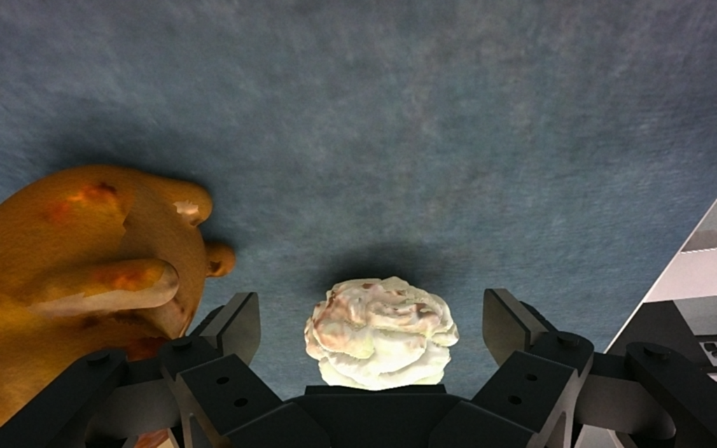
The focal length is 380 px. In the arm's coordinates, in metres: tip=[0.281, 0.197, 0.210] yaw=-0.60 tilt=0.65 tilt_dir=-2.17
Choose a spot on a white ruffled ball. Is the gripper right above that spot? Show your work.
White ruffled ball: at (411, 339)
Going straight down, the gripper lands at: (366, 136)
Gap right in the image ~ 0.029 m
Gap up in the image ~ -0.123 m
Image right, in the arm's axes = (cos(yaw), sin(yaw)) = (cos(-0.60), sin(-0.60)) = (0.825, -0.565)
Image up, in the arm's axes = (-sin(yaw), cos(yaw)) = (0.565, 0.825)
Move = gap right * image right + gap up * image up = 0.029 * (0.825, -0.565) + (-0.123) * (0.565, 0.825) = (-0.046, -0.118) m
Goal = tip + move = (0.281, 0.197) + (-0.046, -0.118) = (0.235, 0.079) m
Distance to move = sqrt((-0.046)**2 + (-0.118)**2) = 0.127 m
Lined up (within 0.02 m)? 0.127 >= 0.02, so no
